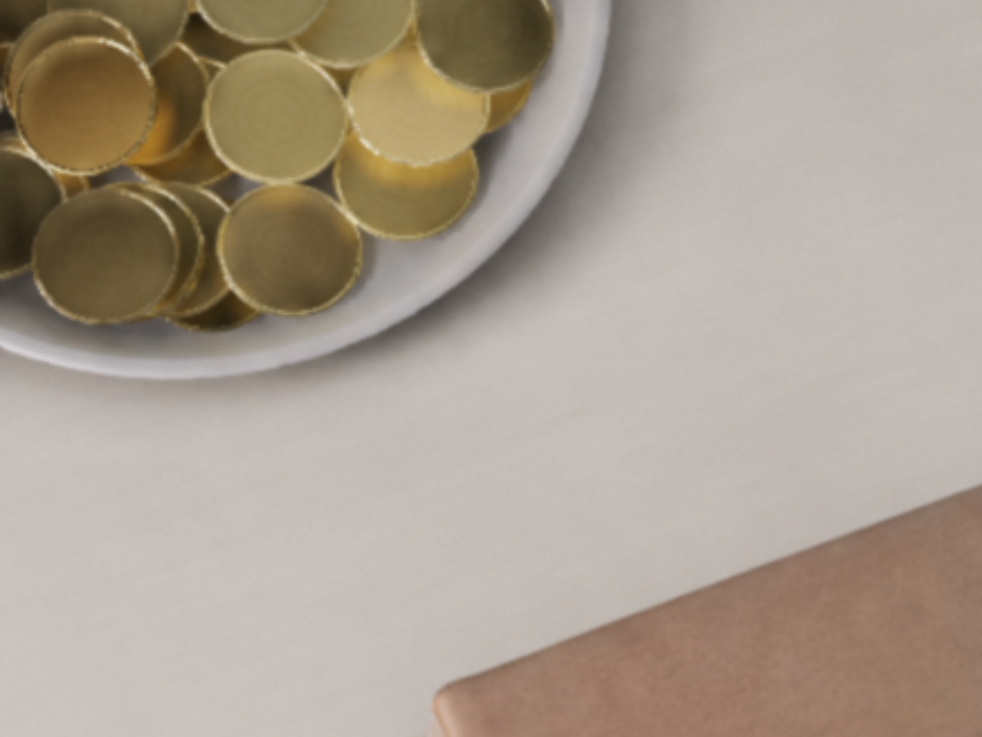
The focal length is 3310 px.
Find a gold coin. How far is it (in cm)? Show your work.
Position in the image: (299, 106)
Opposite edges: (205, 117), (348, 117)
Size in the image = 348 − 205 = 143 px
True size ≈ 3.3 cm
Distance from the camera = focal length × true size / size in the image = 3310 × 3.3 / 143 = 76.4 cm
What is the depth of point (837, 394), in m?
0.762
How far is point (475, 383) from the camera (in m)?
0.760
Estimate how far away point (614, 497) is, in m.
0.750
